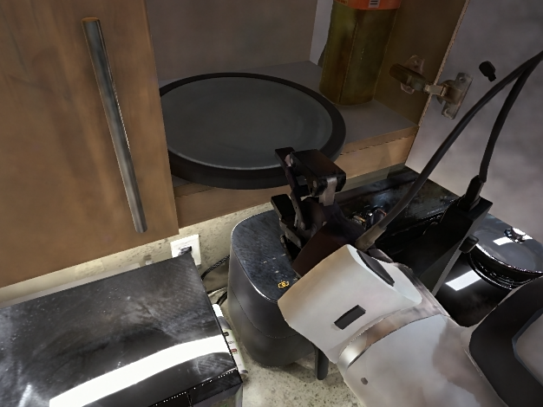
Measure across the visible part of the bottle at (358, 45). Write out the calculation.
Physical size ≈ 9.1 cm
Edge pixels: (327, 41), (385, 50)
Size in the image = sqrt((385 - 327)^2 + (50 - 41)^2) = 59 px
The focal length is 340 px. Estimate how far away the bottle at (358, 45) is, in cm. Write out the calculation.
Distance = focal length * physical size / size in the image = 340 * 9.1 / 59 = 52.4 cm
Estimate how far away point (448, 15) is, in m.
0.451
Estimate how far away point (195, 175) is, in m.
0.393
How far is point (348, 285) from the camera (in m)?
0.206
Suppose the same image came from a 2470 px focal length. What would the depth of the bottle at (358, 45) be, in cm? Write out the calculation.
Distance = focal length * physical size / size in the image = 2470 * 9.1 / 59 = 381.0 cm
